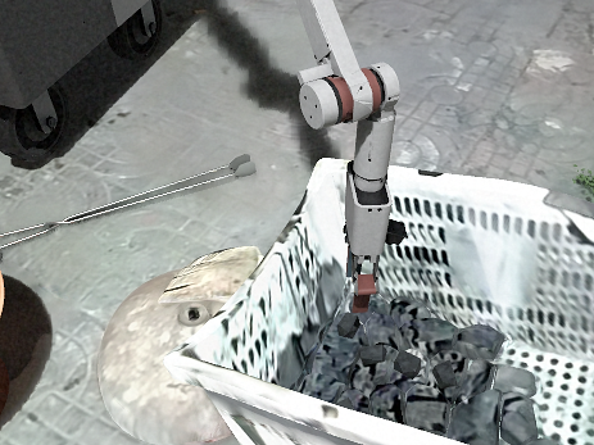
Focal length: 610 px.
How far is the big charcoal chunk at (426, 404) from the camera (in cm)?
78.4
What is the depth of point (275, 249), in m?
0.77
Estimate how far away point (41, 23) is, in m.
0.98
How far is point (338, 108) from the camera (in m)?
0.58
